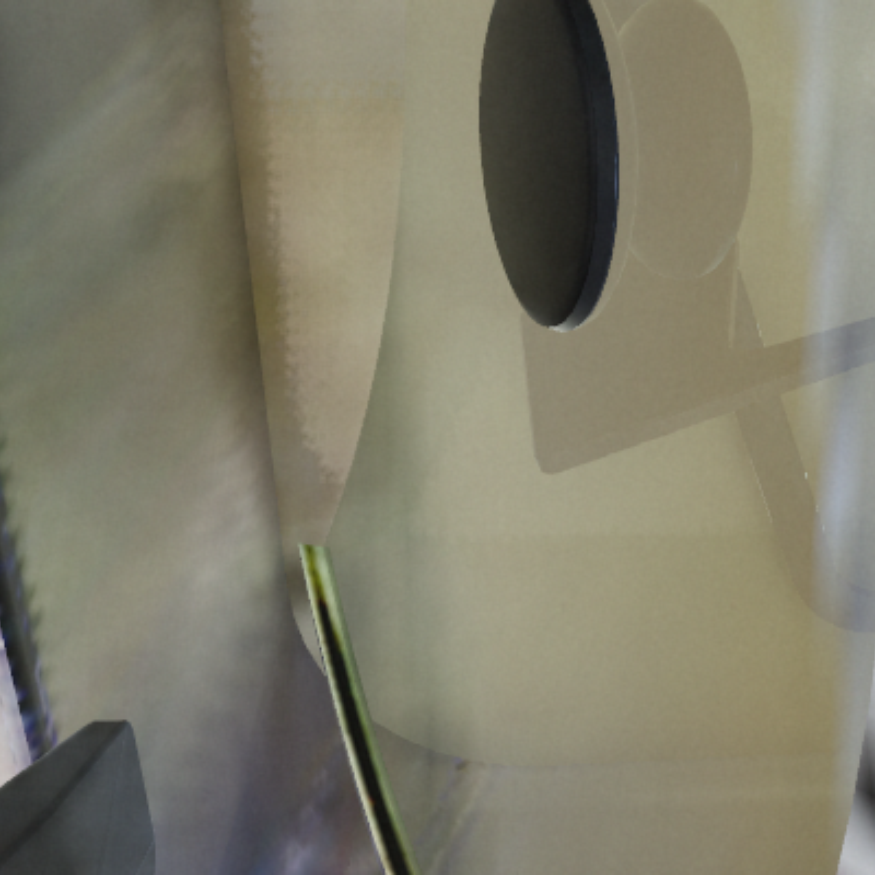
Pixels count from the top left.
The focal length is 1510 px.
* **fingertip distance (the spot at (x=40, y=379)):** 102 mm
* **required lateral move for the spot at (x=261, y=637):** left
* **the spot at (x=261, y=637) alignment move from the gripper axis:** 59 mm left and 110 mm down
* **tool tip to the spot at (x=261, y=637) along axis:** 163 mm
